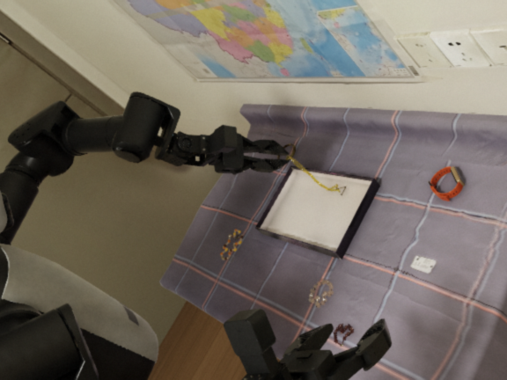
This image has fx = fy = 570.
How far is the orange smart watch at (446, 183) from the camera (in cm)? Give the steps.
Real size ~ 6.3 cm
Edges: (435, 195), (458, 172)
Size in the image = sqrt((458 - 435)**2 + (195 - 172)**2) = 33 px
Depth = focal length * real size / size in the image = 570 * 6.3 / 33 = 108.8 cm
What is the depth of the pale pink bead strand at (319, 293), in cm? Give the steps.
Real size ~ 5.9 cm
Edges: (312, 303), (329, 281)
Size in the image = sqrt((329 - 312)**2 + (303 - 281)**2) = 28 px
Depth = focal length * real size / size in the image = 570 * 5.9 / 28 = 120.1 cm
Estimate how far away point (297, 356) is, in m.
0.741
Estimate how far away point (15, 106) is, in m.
2.282
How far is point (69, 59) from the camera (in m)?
2.383
